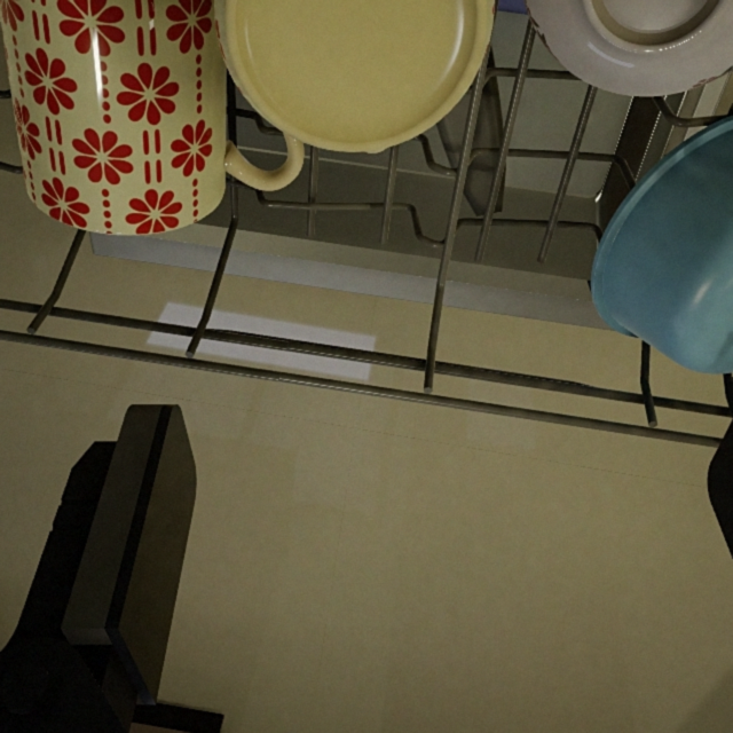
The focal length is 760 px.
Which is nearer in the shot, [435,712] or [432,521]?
[432,521]

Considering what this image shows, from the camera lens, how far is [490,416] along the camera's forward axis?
3.722ft

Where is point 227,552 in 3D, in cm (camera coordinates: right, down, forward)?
(-26.6, 35.5, 144.8)

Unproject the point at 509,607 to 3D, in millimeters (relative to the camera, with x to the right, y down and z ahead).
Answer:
(274, 463, 1455)

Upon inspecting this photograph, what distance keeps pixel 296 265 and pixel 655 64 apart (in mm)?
585

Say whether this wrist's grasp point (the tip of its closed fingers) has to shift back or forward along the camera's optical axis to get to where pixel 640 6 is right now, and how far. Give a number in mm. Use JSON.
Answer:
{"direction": "forward", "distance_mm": 117}

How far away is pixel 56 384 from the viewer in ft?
3.944

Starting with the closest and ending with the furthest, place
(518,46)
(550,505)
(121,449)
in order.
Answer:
(121,449) → (518,46) → (550,505)

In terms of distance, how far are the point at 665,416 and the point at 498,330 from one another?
28.7 centimetres

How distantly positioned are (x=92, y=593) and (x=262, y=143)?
2.220 ft

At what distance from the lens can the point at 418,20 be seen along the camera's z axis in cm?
21.3

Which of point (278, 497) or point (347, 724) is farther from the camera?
point (347, 724)

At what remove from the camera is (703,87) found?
64.0 centimetres

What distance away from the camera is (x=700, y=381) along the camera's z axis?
1045 mm

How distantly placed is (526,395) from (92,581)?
104.3 centimetres

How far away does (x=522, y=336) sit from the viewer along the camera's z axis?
1.031 metres

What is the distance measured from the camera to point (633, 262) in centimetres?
30.2

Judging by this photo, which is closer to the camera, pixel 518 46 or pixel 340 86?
pixel 340 86

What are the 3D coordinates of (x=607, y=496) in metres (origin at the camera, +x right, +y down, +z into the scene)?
(0.387, 0.209, 1.218)

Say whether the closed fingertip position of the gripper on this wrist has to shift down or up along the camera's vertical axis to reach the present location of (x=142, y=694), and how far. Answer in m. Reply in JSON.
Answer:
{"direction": "down", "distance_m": 0.036}

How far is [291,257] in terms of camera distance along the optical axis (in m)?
0.773

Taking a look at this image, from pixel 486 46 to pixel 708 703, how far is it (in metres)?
1.737

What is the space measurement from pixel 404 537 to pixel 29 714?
1305mm

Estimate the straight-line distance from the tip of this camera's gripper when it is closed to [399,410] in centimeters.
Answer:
102.7

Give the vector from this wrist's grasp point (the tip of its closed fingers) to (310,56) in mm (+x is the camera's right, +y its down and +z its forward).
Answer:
(-30, -96, 93)

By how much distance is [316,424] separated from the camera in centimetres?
119.0

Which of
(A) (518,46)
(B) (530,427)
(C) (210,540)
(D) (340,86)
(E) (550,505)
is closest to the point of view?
(D) (340,86)
